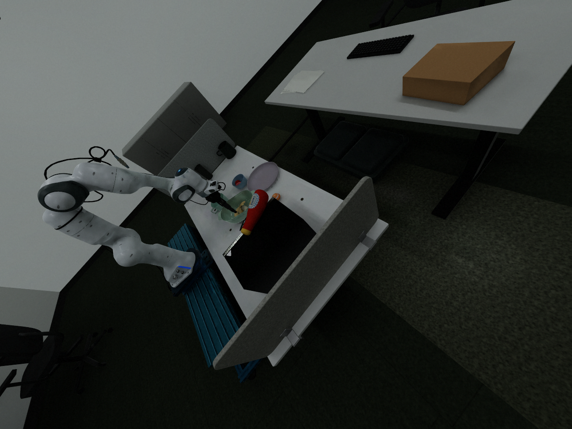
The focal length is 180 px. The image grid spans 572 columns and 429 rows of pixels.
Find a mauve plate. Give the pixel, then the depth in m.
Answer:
(258, 176), 1.370 m

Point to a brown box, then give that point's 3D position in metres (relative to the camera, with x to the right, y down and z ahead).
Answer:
(470, 63), at (0.678, -0.555, 0.669)

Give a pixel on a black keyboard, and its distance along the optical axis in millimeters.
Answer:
[393,47], 1040 millimeters

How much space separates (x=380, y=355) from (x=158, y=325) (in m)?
2.179

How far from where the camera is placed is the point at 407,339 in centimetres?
101.0

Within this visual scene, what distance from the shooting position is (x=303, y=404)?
3.602 feet

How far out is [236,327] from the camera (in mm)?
897

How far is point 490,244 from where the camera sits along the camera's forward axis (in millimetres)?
1027

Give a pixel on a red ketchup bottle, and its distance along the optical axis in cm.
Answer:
(258, 207), 83.0 cm

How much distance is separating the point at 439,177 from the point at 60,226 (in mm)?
2079

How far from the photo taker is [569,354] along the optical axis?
0.761 meters

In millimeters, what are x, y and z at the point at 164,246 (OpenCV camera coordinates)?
(-680, 178, 1017)

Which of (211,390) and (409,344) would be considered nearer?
(409,344)

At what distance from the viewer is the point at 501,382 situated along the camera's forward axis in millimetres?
807

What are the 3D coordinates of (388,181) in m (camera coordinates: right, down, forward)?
(0.831, -0.267, 1.483)

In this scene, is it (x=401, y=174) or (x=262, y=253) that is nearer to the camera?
(x=262, y=253)

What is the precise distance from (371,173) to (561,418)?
1392 millimetres

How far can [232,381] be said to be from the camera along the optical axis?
1.354 meters

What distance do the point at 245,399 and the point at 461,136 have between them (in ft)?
8.063

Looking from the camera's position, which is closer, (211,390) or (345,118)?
(211,390)

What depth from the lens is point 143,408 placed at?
160.7 cm
